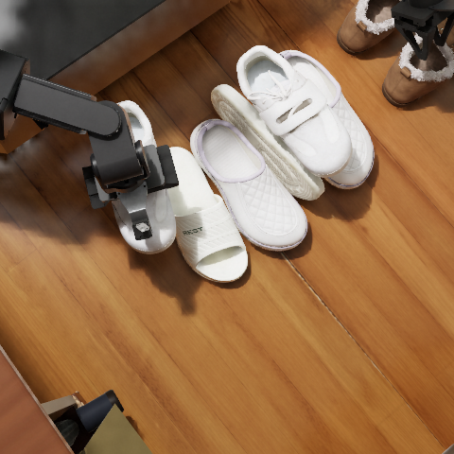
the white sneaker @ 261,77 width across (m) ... 0.10
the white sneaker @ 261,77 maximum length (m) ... 0.25
